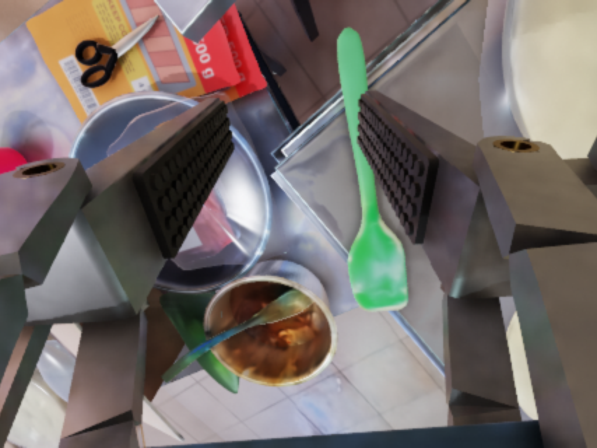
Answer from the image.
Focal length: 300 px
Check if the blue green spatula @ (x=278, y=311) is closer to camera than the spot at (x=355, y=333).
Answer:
Yes.
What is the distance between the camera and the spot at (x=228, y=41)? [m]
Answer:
Around 0.383 metres.
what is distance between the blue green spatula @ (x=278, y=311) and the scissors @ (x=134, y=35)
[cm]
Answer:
Around 42.2 centimetres.
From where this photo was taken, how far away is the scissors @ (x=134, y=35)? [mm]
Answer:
Around 379 millimetres.
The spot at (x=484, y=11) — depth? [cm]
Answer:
Around 20.4 centimetres.
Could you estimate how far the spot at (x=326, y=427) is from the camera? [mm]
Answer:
Around 1418 millimetres.
